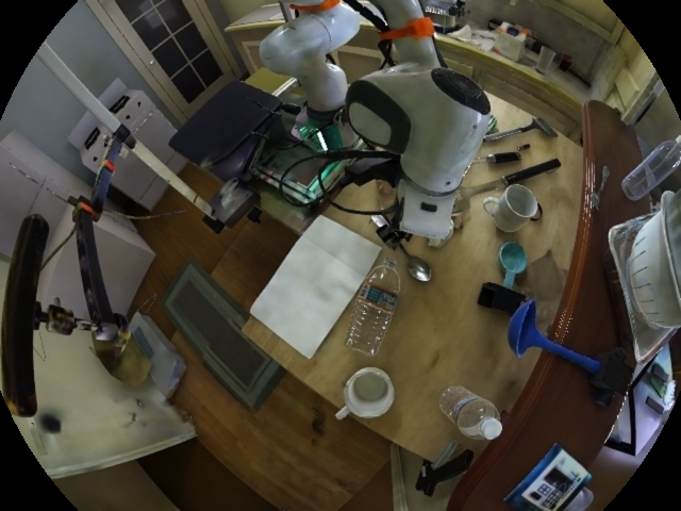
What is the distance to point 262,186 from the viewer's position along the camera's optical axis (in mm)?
754

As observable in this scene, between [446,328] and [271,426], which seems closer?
[446,328]

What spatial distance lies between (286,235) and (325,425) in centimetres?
120.9

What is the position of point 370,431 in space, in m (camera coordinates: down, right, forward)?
(0.991, 0.171, 1.174)

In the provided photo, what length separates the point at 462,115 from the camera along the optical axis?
191 mm

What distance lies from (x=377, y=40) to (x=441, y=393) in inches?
64.35

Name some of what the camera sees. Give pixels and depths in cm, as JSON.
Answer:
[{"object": "plastic water bottle", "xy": [358, 336], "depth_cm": 43.6}, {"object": "rectangular tray", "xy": [616, 274], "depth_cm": 25.1}, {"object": "metal spoon", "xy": [425, 273], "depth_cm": 50.2}, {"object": "black clamp", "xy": [427, 481], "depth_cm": 32.8}, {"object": "white paper sheet", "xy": [339, 269], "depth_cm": 53.6}]

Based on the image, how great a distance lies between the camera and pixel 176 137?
2.302ft

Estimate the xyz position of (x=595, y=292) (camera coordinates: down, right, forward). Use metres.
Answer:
(0.066, 0.460, 0.285)

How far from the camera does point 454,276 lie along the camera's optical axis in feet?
1.632

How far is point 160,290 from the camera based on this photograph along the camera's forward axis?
1.679 metres

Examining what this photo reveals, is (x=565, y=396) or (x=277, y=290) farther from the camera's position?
(x=277, y=290)

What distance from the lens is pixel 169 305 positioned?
63.59 inches

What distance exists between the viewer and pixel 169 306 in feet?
5.290

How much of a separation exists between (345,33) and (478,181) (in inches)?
18.68

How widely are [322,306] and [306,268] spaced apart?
8.9cm

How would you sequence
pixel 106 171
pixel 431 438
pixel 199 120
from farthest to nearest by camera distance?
pixel 199 120 → pixel 431 438 → pixel 106 171

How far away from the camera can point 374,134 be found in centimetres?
27.3
